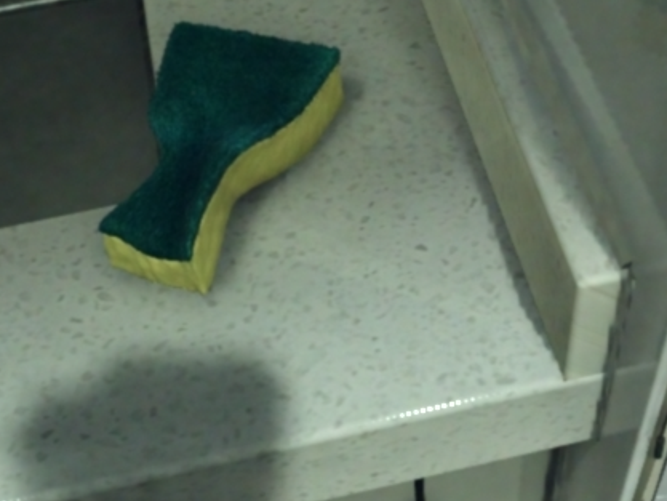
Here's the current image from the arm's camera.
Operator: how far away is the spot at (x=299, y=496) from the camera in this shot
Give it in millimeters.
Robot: 322
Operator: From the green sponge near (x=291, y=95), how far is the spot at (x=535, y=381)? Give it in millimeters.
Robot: 117
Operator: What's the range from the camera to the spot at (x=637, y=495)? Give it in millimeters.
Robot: 317
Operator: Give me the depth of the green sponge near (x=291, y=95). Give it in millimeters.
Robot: 343
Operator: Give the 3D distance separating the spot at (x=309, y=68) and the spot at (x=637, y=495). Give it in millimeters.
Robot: 165
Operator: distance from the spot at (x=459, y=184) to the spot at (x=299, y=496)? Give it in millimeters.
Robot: 109
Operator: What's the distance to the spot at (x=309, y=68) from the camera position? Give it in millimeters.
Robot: 351
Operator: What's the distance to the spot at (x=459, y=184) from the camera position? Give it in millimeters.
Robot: 347
